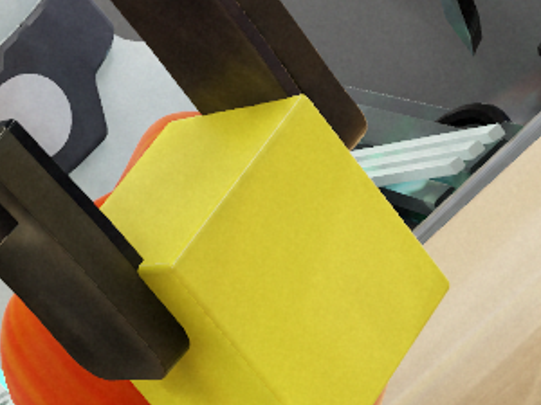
Query: Report the depth value at point 211,65. Roughly is fine.
Result: About 11 inches.
Query: Distance of the yellow block seen at 293,373 from the lens? Roughly is fine.
Result: About 10 inches.
Query: Note to self: check how much farther point 480,317 is from the camera than point 201,191. Roughly is fine.
Result: About 8 inches.
Query: Which one is more in the foreground, point 437,6 or point 534,335?
Result: Point 534,335.
